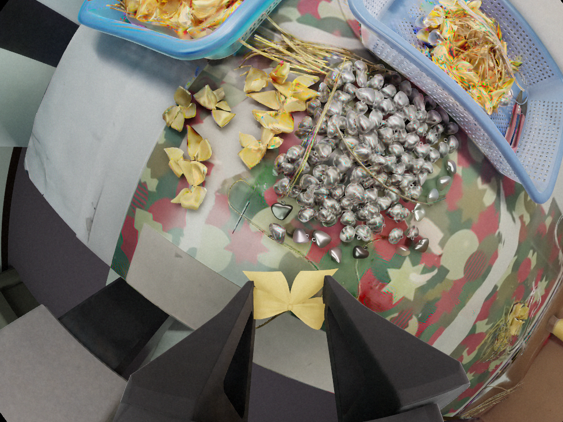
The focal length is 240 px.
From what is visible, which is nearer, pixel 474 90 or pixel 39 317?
pixel 474 90

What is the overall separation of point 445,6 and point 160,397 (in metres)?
0.335

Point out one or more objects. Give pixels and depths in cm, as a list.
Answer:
- pale grey strip (169, 283): 22.4 cm
- small light blue basket (379, 30): 12.1 cm
- yellow folded decoration (287, 125): 18.6 cm
- yellow bow (270, 287): 10.8 cm

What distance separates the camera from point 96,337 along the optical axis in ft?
0.747

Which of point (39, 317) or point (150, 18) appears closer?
point (150, 18)

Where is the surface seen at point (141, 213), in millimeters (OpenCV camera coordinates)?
(-142, 2, 215)

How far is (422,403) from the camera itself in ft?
0.102

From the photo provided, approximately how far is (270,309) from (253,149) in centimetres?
13.3

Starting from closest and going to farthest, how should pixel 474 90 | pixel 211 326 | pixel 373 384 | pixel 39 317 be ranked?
1. pixel 373 384
2. pixel 211 326
3. pixel 474 90
4. pixel 39 317

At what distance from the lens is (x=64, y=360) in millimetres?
154

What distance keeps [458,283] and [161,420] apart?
0.961 ft

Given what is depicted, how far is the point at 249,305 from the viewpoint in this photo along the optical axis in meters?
0.094

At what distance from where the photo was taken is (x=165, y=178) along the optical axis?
0.684ft

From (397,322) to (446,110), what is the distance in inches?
8.97

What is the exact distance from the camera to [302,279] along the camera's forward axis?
10.7cm

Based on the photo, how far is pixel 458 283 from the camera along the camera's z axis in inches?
8.38

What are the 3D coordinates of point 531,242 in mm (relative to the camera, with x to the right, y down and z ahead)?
(347, 43, 201)

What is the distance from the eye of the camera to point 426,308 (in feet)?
0.717
